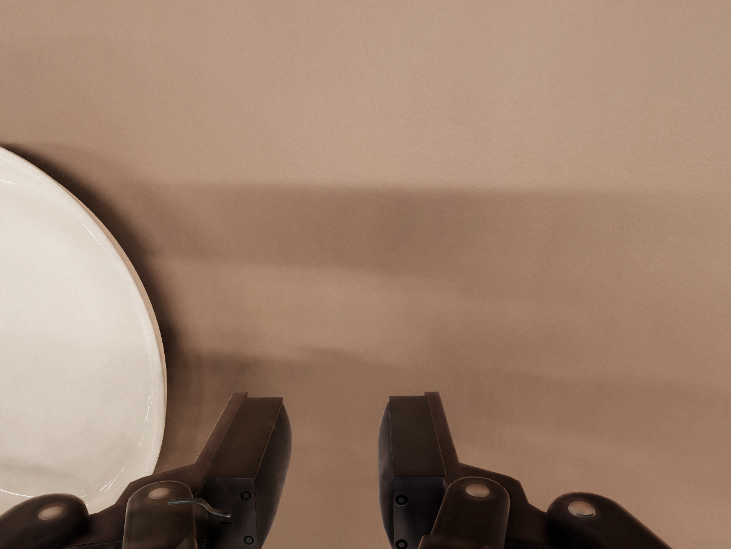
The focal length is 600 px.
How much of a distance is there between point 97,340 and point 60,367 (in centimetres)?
2.6

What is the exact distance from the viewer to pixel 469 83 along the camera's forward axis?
8.37 inches

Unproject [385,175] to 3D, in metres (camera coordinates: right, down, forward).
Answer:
(0.008, -0.038, 0.227)

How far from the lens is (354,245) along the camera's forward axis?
237 millimetres

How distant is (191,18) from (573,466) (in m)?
0.23

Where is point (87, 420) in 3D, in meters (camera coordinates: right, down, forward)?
(-0.131, 0.068, 0.280)

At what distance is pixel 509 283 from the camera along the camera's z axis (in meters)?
0.23

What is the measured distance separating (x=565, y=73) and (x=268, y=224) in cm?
12.4

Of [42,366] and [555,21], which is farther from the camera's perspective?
[42,366]

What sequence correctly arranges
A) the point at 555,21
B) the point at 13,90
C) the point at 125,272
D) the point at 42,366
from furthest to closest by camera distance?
the point at 42,366 → the point at 13,90 → the point at 125,272 → the point at 555,21

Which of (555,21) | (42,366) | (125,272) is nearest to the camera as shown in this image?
(555,21)

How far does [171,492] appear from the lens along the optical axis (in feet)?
0.38

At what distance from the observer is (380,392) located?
24.9cm

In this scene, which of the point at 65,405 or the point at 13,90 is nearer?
the point at 13,90

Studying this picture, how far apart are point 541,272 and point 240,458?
0.13 meters

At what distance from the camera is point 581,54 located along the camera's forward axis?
202mm

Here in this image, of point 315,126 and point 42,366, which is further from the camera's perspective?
point 42,366

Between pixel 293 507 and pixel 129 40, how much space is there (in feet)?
0.69

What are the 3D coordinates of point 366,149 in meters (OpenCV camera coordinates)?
(0.000, -0.047, 0.227)

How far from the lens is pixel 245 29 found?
8.94 inches

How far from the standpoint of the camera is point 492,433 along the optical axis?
241 mm

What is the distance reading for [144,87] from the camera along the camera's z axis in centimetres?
24.2

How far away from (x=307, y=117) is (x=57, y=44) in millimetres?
112
